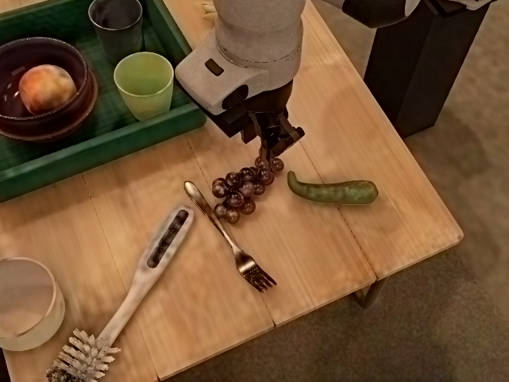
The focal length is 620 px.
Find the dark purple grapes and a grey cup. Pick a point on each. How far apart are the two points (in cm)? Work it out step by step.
Dark purple grapes: pixel (248, 183), depth ≈ 84.5 cm
Grey cup: pixel (117, 36), depth ≈ 88.8 cm
Gap across the image ≈ 28.3 cm
Depth gap = 88.8 - 84.5 = 4.3 cm
Distance = sqrt(gap across the image^2 + depth gap^2) = sqrt(28.3^2 + 4.3^2) = 28.6 cm
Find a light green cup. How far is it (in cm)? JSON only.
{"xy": [140, 90], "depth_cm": 92.3}
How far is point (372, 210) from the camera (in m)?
0.889
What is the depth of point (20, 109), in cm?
87.2
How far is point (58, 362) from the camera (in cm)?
70.8
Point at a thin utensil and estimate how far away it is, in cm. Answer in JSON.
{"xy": [241, 259], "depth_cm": 81.8}
